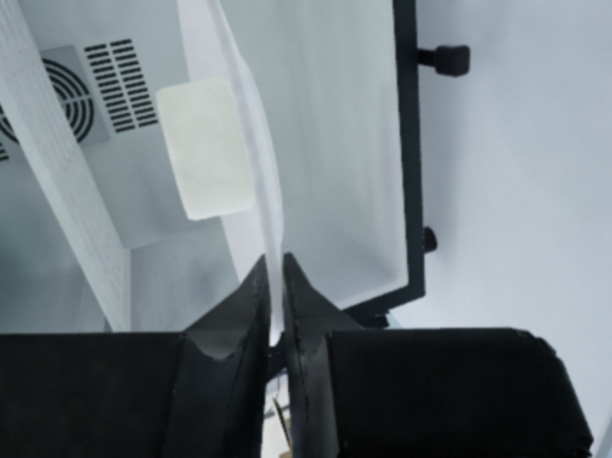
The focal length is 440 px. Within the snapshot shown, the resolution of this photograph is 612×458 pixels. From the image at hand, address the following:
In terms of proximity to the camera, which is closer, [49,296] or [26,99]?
[26,99]

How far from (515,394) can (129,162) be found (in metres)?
0.509

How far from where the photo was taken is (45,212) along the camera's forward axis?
1.577 ft

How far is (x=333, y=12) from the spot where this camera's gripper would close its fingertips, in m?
0.286

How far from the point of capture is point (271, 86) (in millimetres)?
506

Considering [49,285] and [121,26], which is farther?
[49,285]

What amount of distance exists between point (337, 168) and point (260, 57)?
0.153 meters

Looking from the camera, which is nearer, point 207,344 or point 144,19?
point 207,344

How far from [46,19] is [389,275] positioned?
399mm

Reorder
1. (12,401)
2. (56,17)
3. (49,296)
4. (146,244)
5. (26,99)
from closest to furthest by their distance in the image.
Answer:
(12,401) → (26,99) → (56,17) → (49,296) → (146,244)

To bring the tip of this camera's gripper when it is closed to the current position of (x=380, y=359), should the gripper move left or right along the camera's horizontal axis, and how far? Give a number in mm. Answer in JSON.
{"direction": "right", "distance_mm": 16}

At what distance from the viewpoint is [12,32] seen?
1.153ft

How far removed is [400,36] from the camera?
1.008 feet

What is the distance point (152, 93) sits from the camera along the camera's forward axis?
0.467 metres

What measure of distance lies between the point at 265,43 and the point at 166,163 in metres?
0.174

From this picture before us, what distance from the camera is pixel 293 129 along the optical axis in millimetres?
537

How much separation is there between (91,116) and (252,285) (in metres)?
0.415

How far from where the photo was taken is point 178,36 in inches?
17.83

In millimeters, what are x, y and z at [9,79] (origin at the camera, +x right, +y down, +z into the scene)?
(-204, -103, 302)

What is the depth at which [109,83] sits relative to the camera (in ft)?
1.474

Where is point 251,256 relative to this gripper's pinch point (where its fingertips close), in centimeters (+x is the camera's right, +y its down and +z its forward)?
(-1.7, 0.7, 7.3)

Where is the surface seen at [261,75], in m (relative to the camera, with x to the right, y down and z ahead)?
(-0.050, -0.174, 0.497)

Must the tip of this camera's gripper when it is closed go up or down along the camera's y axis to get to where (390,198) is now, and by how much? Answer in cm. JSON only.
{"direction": "up", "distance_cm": 3.3}

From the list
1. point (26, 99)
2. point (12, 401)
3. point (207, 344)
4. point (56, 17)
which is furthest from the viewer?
point (56, 17)

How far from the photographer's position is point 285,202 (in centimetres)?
57.2

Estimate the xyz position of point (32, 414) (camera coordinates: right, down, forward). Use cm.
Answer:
(-2.1, 1.4, 3.3)

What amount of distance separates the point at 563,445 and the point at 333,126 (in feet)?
1.394
